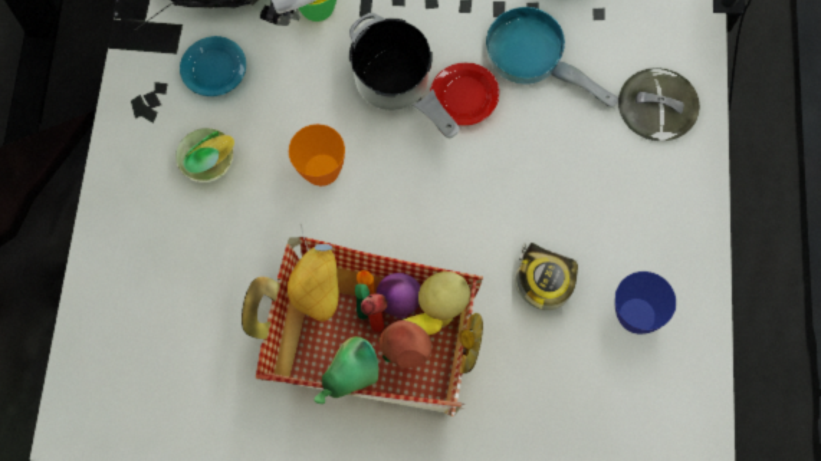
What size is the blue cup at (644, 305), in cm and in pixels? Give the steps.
Actual span ≈ 8.3 cm
Opposite edges: (644, 271), (644, 334)
Span in the image = 334 − 271 = 63 px
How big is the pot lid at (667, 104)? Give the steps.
Actual span ≈ 11.4 cm
Opposite edges: (618, 104), (699, 104)
Span in the image = 699 − 618 = 81 px
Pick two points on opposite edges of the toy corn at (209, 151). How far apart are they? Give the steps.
Actual span ≈ 7.8 cm
Opposite edges: (186, 169), (230, 136)
Span in the image = √((230 − 186)² + (169 − 136)²) = 55 px
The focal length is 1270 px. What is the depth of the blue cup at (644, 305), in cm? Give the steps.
Depth = focal length × actual span / span in the image = 1270 × 8.3 / 63 = 167.3 cm
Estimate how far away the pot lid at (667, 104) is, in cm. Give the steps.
Depth = focal length × actual span / span in the image = 1270 × 11.4 / 81 = 178.7 cm
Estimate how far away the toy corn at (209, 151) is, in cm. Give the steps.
Depth = focal length × actual span / span in the image = 1270 × 7.8 / 55 = 180.1 cm
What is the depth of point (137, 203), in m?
1.804
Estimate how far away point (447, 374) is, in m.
1.668
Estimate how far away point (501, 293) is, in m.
1.718
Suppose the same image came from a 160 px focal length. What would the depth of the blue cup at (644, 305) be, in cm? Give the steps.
Depth = focal length × actual span / span in the image = 160 × 8.3 / 63 = 21.1 cm
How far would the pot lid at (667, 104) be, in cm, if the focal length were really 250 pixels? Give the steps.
Depth = focal length × actual span / span in the image = 250 × 11.4 / 81 = 35.2 cm
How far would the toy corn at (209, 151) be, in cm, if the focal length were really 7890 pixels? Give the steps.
Depth = focal length × actual span / span in the image = 7890 × 7.8 / 55 = 1118.9 cm
